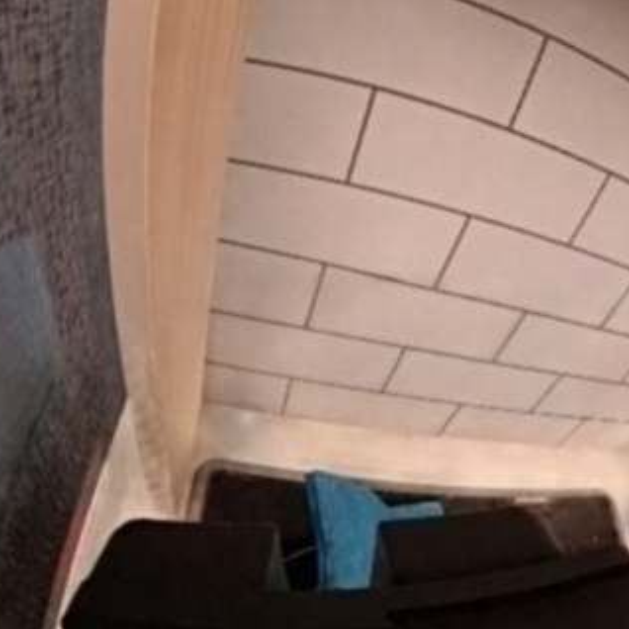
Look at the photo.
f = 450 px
depth of the surface at (x=380, y=93) (cm) = 13.5
est. distance the surface at (x=380, y=93) to the surface at (x=511, y=402) (cm) = 19.0
distance the surface at (x=80, y=412) to the surface at (x=459, y=507) (cm) = 32.8
camera-to-surface at (x=2, y=299) distance (cm) = 21.5
the surface at (x=80, y=412) depth (cm) = 37.0
